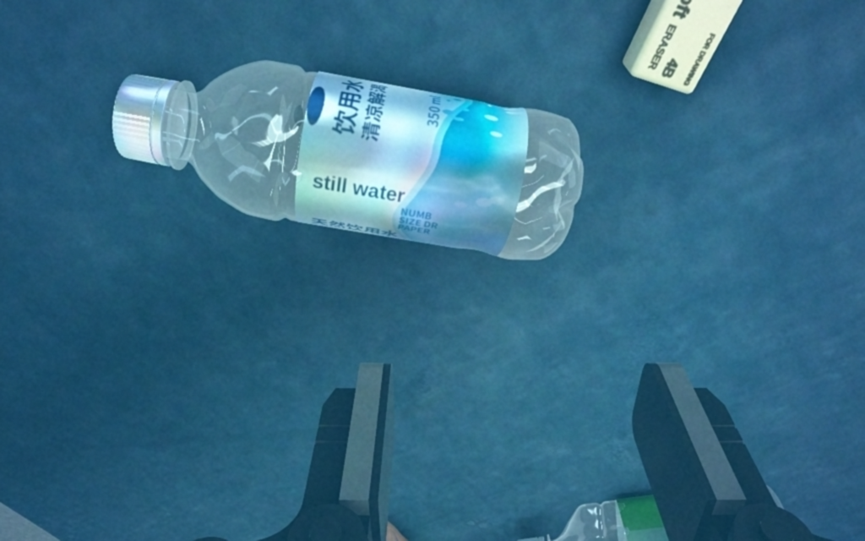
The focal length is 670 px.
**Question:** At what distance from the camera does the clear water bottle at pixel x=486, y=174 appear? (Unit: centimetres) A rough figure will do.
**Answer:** 23 centimetres

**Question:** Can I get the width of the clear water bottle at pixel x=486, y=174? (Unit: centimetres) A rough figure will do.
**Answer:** 5 centimetres

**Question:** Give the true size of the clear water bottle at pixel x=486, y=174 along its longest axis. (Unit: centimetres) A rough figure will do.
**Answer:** 15 centimetres

